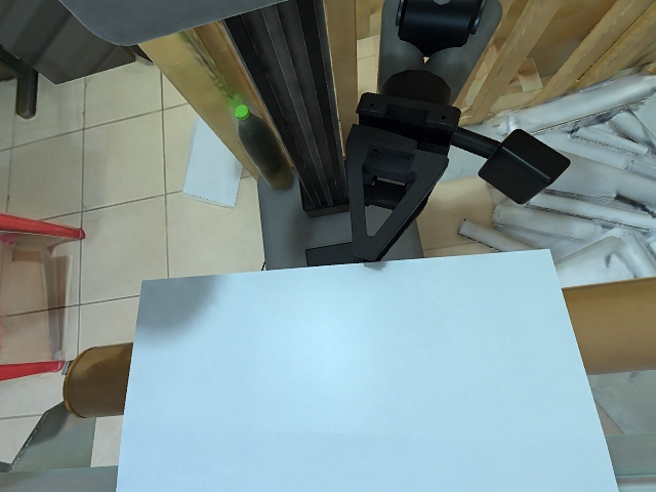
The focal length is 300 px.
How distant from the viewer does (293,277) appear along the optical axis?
244mm

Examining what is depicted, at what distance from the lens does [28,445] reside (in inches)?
12.47

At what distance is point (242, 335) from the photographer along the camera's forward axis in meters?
0.236

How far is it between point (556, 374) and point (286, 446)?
7.29 inches

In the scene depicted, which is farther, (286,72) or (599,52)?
(599,52)

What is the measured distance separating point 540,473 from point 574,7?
1781 mm

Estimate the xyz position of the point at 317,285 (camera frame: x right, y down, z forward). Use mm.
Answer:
(-10, 32, 240)

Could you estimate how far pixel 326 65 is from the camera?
14.32 inches

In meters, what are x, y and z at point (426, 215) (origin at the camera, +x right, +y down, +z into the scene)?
(0.341, -0.105, 1.084)

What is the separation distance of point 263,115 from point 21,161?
4.682 ft

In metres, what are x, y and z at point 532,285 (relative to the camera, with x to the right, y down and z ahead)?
(0.143, 0.028, 0.223)

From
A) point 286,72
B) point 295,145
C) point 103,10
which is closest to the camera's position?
point 103,10

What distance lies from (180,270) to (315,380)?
109.1 centimetres

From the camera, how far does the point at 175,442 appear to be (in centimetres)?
21.9

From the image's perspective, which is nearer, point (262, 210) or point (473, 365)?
point (473, 365)

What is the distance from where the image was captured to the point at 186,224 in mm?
1182

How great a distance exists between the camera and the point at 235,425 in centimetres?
21.7

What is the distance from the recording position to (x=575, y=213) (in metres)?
0.989

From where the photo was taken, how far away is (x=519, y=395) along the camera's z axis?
0.204 metres

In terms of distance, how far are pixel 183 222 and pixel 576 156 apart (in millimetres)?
1373

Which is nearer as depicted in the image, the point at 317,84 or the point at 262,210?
the point at 317,84

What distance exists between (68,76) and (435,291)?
1.969 metres

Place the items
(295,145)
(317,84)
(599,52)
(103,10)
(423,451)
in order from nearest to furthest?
(103,10)
(423,451)
(317,84)
(295,145)
(599,52)
